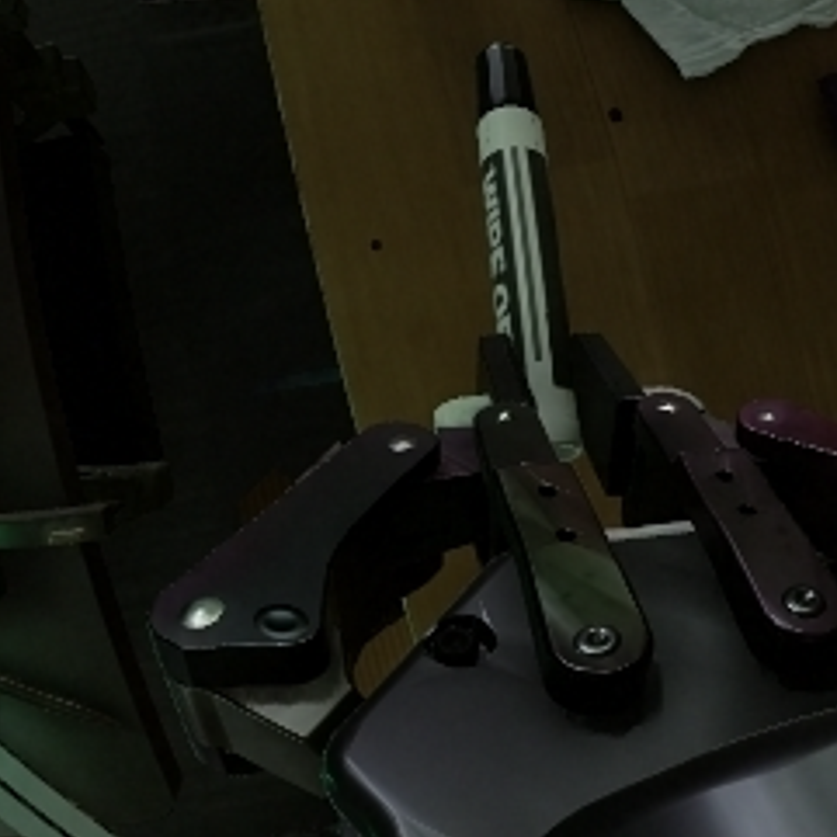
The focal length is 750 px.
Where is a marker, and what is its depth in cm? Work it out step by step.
Pixel: (512, 237)
Endpoints: (494, 289), (562, 281)
Apparent span = √((562 - 494)² + (289 - 281)²) = 68 px
Actual span ≈ 1.6 cm
Distance from the camera = focal length · actual span / apparent span = 750 · 1.6 / 68 = 17.6 cm
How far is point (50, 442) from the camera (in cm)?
31.3
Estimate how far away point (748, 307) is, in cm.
34.3
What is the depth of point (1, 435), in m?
0.309
